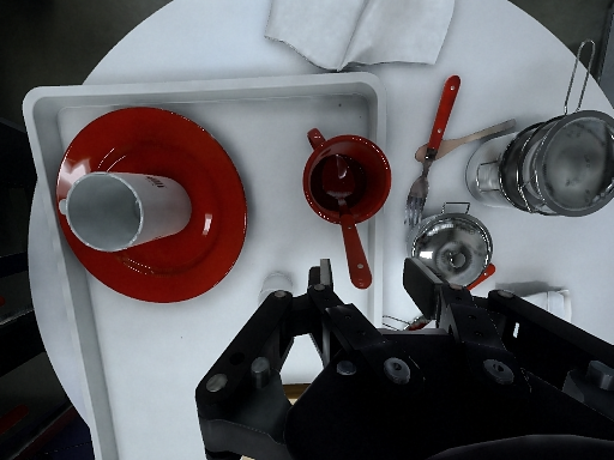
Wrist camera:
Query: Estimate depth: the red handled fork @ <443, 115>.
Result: Approx. 304 mm
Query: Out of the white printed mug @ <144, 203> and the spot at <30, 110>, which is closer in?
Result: The white printed mug @ <144, 203>
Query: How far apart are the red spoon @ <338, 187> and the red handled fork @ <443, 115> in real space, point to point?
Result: Approx. 156 mm
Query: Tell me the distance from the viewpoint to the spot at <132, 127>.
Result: Approx. 310 mm
